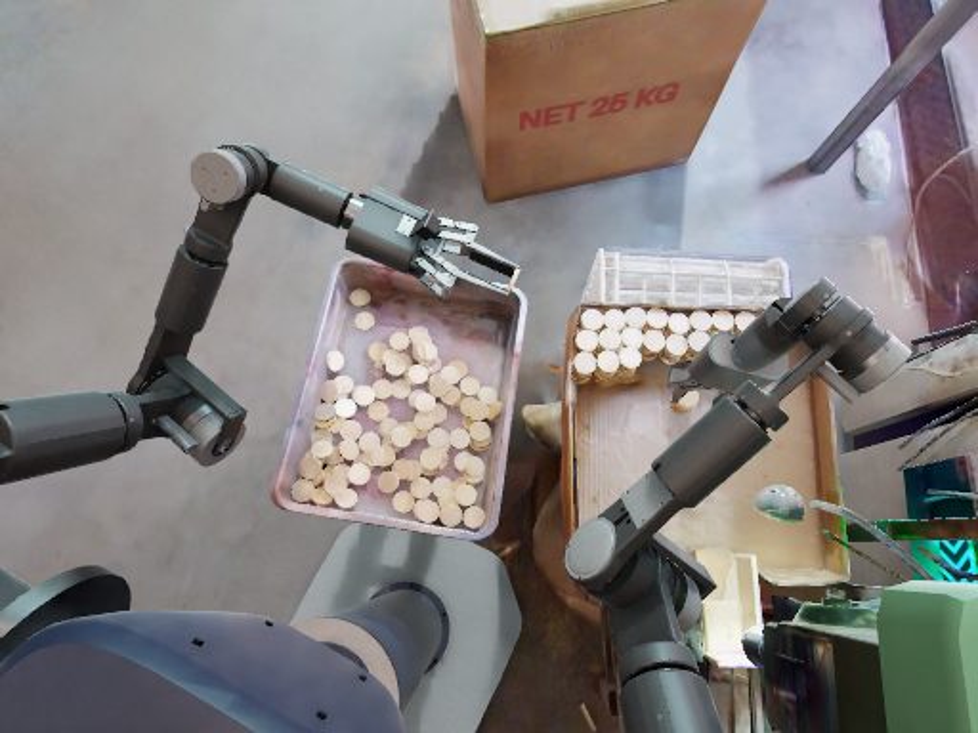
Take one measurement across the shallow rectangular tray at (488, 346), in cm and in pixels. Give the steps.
Real size ≈ 34.1 cm
Edge pixels: (300, 380), (511, 415)
Apparent size = √((511 - 300)² + (415 - 380)²) = 214 px
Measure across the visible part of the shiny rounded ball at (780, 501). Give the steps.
Real size ≈ 4.4 cm
Edge pixels: (780, 484), (780, 521)
Apparent size = 521 - 484 = 37 px
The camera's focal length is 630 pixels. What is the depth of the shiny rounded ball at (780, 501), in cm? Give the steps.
Depth = focal length × real size / apparent size = 630 × 4.4 / 37 = 74.9 cm
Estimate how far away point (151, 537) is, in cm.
155.4
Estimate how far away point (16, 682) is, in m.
0.371
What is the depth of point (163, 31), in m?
2.003
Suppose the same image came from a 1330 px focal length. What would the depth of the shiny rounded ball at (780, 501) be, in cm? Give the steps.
Depth = focal length × real size / apparent size = 1330 × 4.4 / 37 = 158.2 cm
